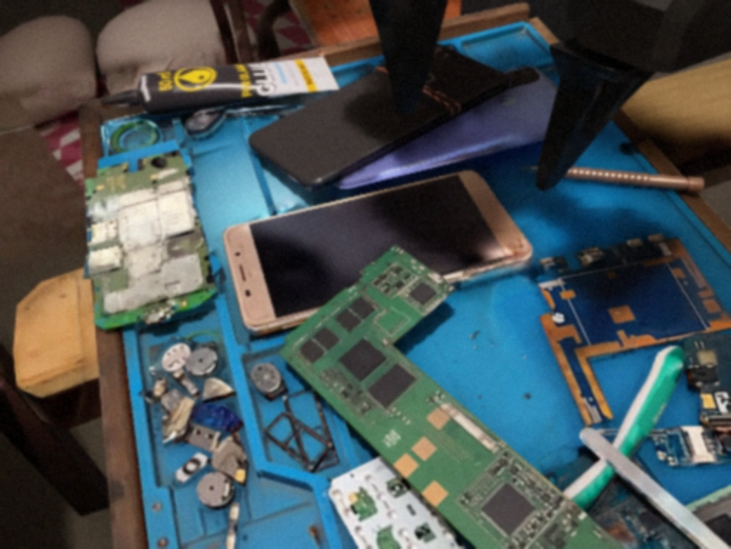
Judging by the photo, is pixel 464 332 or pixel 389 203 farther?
pixel 389 203

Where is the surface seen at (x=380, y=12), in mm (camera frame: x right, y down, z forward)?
(7, -121, 332)

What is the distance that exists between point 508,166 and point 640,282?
11.1cm

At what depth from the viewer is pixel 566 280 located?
37.5 cm

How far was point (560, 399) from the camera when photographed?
1.098 ft

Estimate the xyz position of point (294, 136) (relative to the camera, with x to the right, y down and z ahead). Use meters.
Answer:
(-0.043, -0.084, 0.439)

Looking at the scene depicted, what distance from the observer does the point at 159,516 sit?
0.990 ft

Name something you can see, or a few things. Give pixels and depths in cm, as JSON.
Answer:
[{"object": "black phone", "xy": [341, 143], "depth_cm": 42.9}, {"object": "blue board", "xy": [678, 302], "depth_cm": 36.2}, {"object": "large green circuit board", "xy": [403, 396], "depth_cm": 31.7}, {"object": "rose-gold phone", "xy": [304, 245], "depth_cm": 38.8}, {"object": "shielded green circuit board", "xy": [129, 272], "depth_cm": 38.0}, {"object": "purple phone", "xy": [490, 132], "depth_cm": 43.7}]

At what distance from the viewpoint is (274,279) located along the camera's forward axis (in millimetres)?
373

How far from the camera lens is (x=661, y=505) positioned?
11.11 inches

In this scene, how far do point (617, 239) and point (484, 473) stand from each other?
0.561ft

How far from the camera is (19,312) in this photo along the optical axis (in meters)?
0.415

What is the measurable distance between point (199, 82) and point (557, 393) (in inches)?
11.60

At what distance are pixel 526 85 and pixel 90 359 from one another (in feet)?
1.036

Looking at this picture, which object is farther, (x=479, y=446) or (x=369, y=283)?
(x=369, y=283)

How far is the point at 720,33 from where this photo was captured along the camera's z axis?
23.3 cm

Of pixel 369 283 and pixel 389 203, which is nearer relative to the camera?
pixel 369 283

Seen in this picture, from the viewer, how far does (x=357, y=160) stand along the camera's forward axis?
41.6cm
